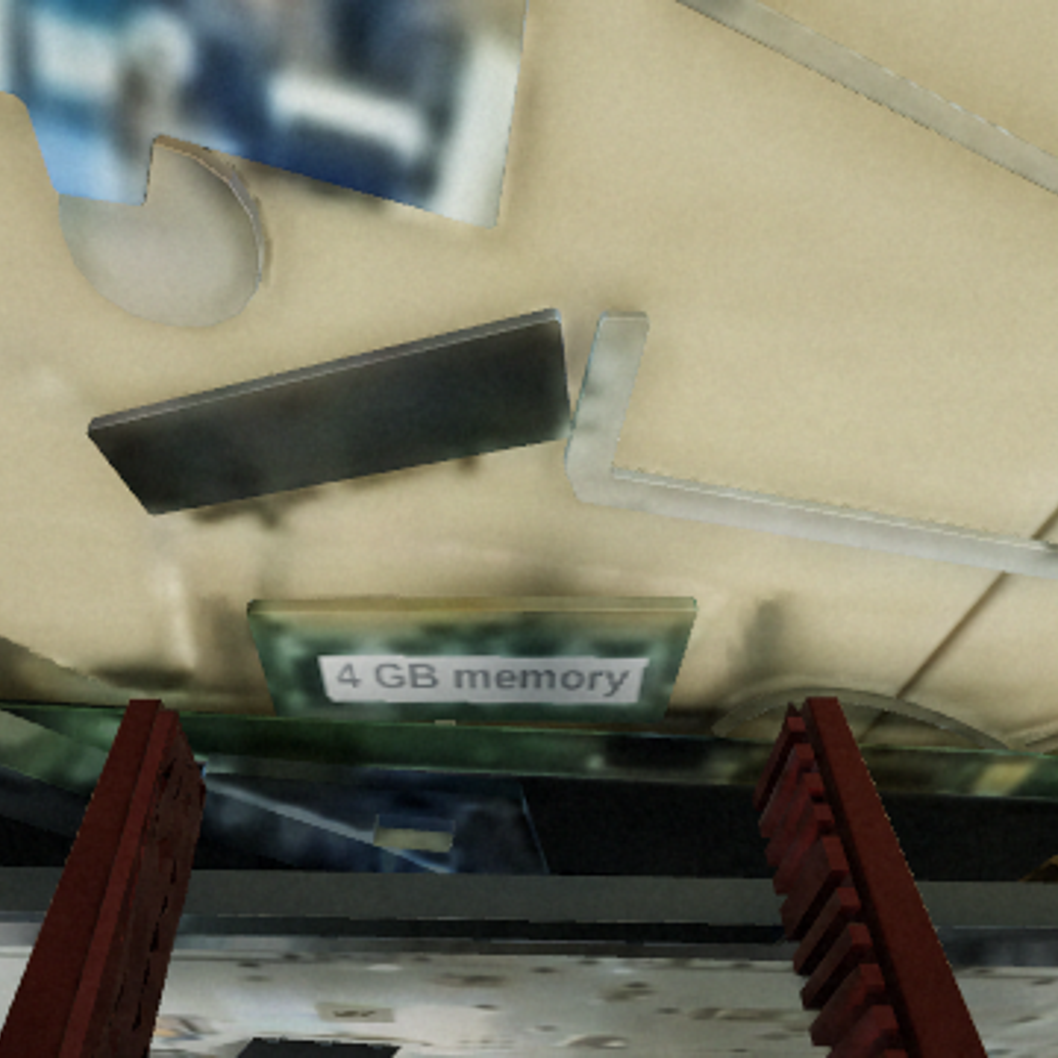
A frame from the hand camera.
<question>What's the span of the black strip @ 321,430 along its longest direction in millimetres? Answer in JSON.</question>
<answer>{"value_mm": 59}</answer>
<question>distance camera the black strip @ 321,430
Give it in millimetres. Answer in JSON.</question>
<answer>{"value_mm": 113}</answer>
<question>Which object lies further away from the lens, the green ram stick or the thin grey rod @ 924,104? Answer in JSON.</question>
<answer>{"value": "green ram stick"}</answer>
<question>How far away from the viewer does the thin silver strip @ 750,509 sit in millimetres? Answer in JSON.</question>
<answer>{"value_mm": 124}</answer>
